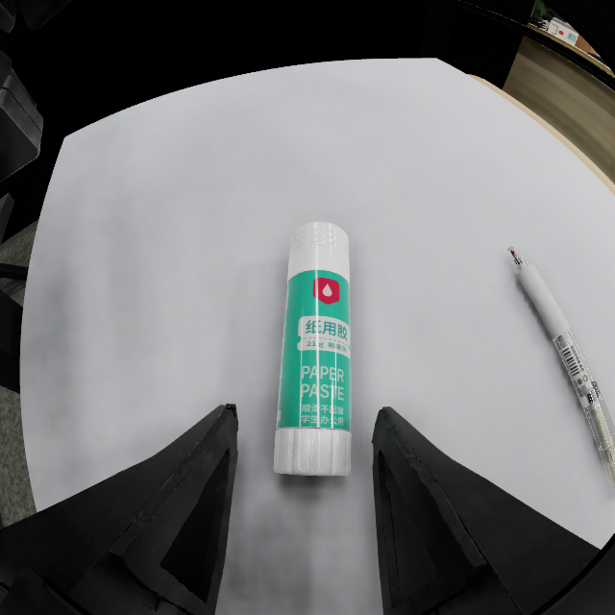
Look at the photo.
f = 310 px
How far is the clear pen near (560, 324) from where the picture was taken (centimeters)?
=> About 11.8 centimeters
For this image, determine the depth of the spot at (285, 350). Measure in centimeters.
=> About 10.6 centimeters
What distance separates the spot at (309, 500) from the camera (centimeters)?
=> About 9.9 centimeters
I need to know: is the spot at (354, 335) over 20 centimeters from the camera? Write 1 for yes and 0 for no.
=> 0
